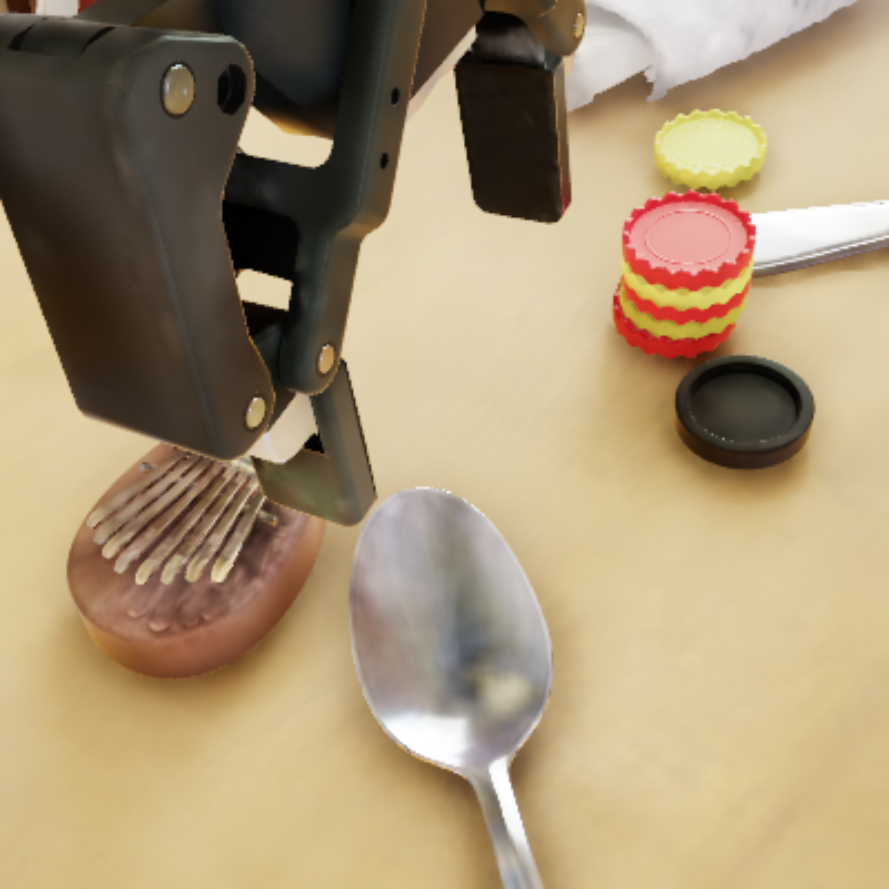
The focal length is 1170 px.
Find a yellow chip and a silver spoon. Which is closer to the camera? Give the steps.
Yellow chip: at (721, 161), depth ≈ 34.3 cm
Silver spoon: at (418, 658), depth ≈ 25.0 cm
Depths: 25.0 < 34.3
Answer: silver spoon
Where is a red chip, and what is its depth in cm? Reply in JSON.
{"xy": [672, 350], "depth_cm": 29.8}
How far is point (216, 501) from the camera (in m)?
0.268
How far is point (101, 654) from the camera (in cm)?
27.0
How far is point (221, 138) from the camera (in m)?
0.139
